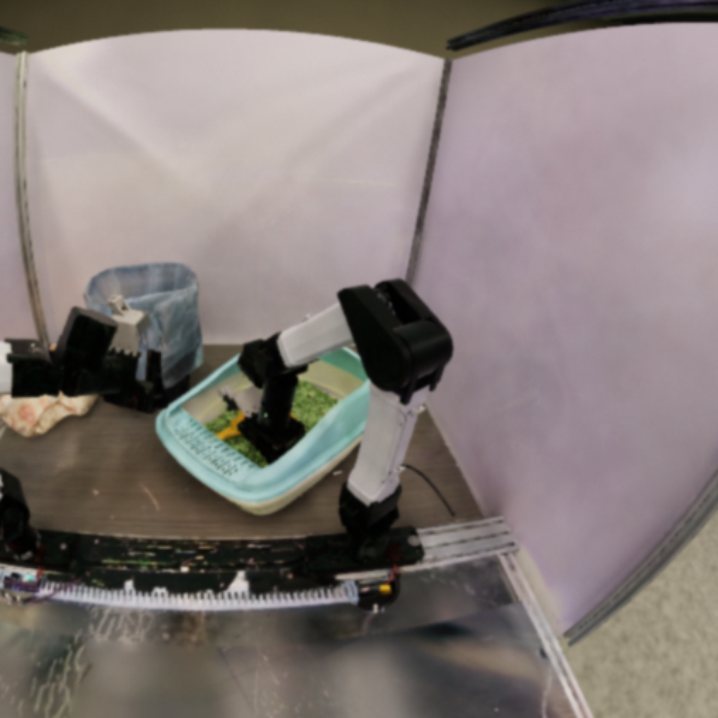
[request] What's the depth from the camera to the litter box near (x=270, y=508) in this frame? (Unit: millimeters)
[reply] 666mm
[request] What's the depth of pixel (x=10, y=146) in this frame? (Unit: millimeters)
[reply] 714mm
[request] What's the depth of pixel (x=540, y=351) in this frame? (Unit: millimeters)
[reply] 676mm
